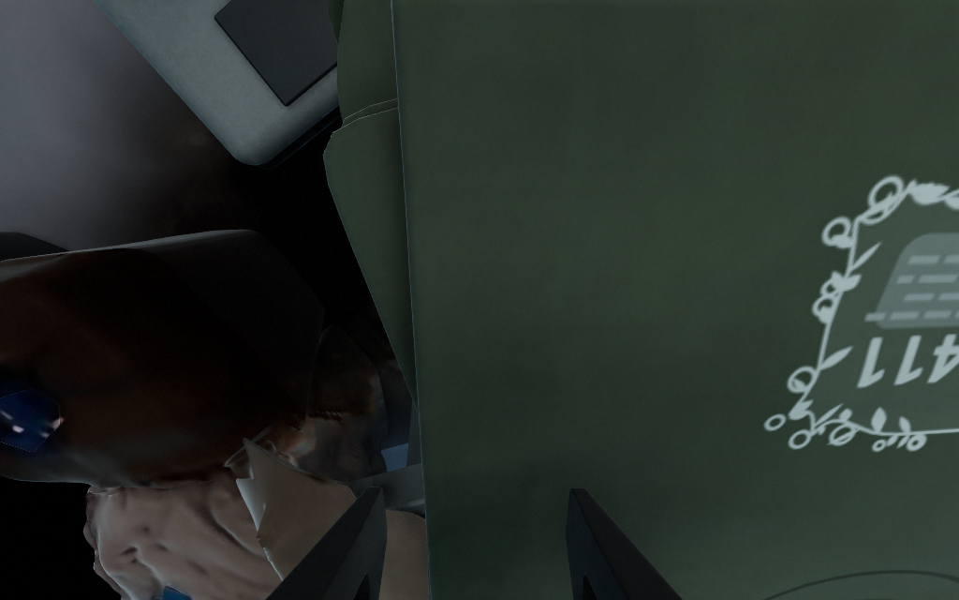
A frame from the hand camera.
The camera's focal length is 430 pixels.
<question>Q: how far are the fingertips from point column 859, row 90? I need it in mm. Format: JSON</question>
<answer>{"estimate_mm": 110}</answer>
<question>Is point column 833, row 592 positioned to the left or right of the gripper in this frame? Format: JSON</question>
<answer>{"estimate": "right"}</answer>
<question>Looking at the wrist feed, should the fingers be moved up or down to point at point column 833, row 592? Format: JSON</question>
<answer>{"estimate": "down"}</answer>
